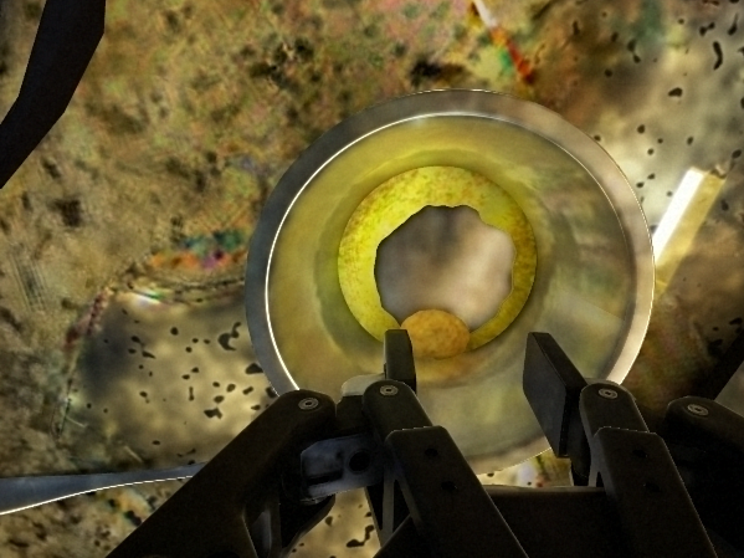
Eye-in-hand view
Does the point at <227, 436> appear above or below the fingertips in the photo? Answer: below
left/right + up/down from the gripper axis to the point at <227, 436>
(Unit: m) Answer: 0.101 metres to the left; 0.071 metres down
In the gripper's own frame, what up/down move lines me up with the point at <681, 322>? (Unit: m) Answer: 0.015 metres down
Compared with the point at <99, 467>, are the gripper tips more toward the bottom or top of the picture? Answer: top
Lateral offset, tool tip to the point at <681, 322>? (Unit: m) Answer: 0.109 metres to the right
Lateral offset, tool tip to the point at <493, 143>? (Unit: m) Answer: 0.012 metres to the right
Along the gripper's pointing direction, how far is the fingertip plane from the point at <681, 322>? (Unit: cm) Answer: 5.9 centimetres
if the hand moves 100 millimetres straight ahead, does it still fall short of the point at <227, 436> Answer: no
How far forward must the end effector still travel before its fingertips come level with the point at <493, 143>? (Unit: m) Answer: 0.027 metres
